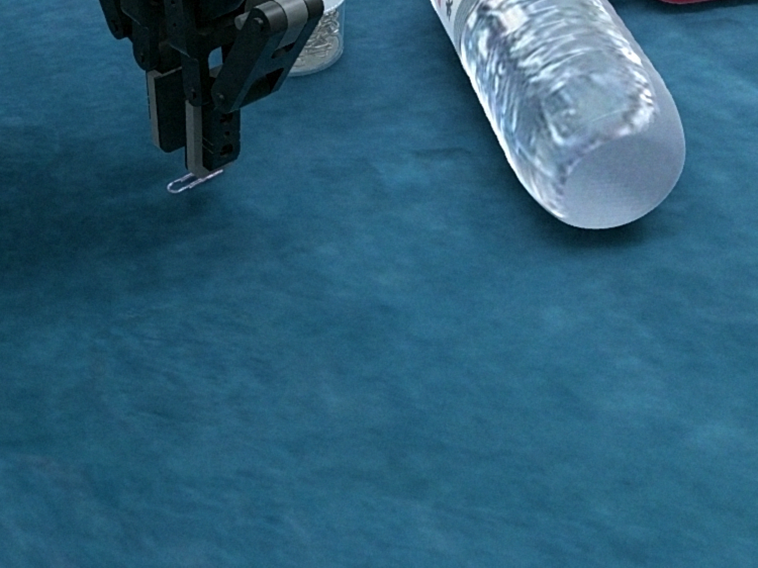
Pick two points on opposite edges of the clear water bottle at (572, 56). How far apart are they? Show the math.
Actual span ≈ 6.6 cm
Endpoints: (481, 102), (627, 29)
Apparent span = √((627 - 481)² + (102 - 29)²) = 163 px
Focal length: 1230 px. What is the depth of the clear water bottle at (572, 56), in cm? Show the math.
Depth = focal length · actual span / apparent span = 1230 · 6.6 / 163 = 49.8 cm
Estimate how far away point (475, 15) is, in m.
0.543
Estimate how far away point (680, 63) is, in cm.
60.3
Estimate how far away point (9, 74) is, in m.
0.597
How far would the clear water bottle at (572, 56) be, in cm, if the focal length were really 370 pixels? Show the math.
Depth = focal length · actual span / apparent span = 370 · 6.6 / 163 = 15.0 cm
